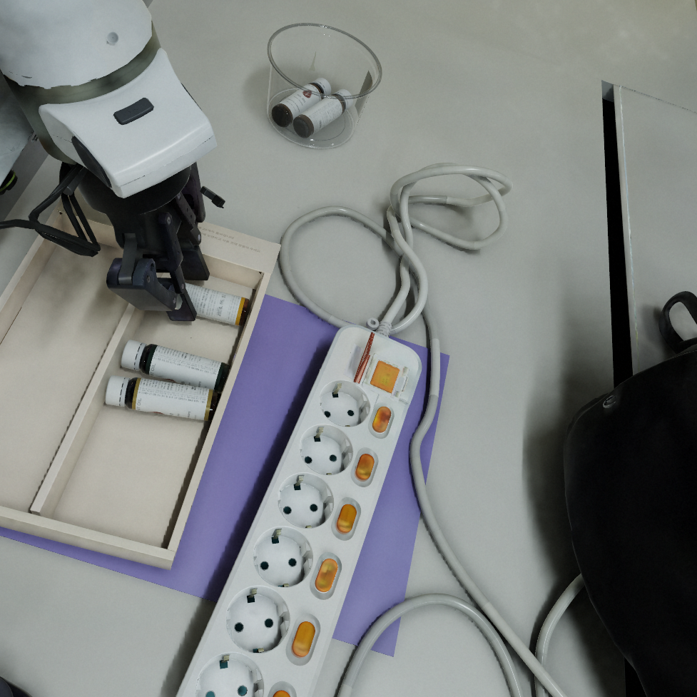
Query: between the coiled light grey cable at (404, 250) and the white power strip at (364, 404) which is further from camera
A) the white power strip
B) the coiled light grey cable
Result: B
Query: Next, the distance between the light grey power cable at (456, 604) and the white power strip at (364, 404).
A) 0.022 m
B) 0.160 m
C) 0.082 m
D) 0.043 m
Result: B
Query: distance camera the white vial at (215, 302)
A) 0.310 m
B) 0.586 m
Result: B
Query: Please tell me the depth of the light grey power cable at (456, 604) as seen from the camera.
A) 0.518 m
B) 0.365 m
C) 0.180 m
D) 0.256 m
Result: A
Query: What's the depth to the point at (608, 480)?
A) 0.494 m
B) 1.165 m
C) 0.759 m
Result: A
Query: If I'm looking through this camera, how far away is the point at (171, 129)?
A) 0.201 m
B) 0.763 m
C) 0.103 m
D) 0.392 m
Result: D
